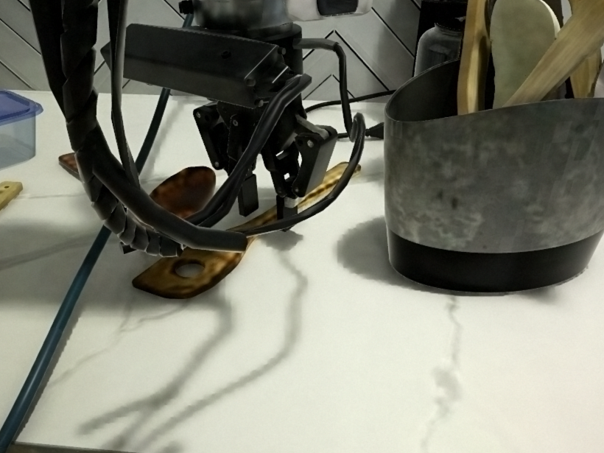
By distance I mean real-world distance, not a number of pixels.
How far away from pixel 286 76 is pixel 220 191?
8.9 centimetres

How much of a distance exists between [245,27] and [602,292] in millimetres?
342

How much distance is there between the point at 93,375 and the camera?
346 millimetres

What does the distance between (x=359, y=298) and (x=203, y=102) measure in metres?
0.512

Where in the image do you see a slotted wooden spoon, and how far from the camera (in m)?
(595, 15), 0.323 m

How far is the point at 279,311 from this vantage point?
40.5cm

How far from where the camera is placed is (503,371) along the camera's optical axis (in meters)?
0.361

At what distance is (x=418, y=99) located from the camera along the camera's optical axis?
0.431m

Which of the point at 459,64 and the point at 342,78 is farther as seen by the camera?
the point at 459,64

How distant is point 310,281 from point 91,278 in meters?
0.178

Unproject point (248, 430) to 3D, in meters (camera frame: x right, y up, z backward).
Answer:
(-0.031, -0.118, -0.314)

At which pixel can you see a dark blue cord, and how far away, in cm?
[13,420], 29.7 cm

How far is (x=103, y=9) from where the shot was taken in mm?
786

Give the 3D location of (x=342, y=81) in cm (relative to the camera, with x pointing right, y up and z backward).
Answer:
(2.7, 9.8, -36.2)

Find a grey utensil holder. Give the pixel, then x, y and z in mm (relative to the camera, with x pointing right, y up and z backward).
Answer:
(446, 195), at (101, 22, -382)

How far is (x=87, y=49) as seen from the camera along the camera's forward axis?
0.440ft

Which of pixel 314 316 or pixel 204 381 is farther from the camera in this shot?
pixel 314 316

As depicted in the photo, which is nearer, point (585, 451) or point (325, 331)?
point (585, 451)

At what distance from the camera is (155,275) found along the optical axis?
16.97 inches

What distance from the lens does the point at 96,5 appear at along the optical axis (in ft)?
0.422
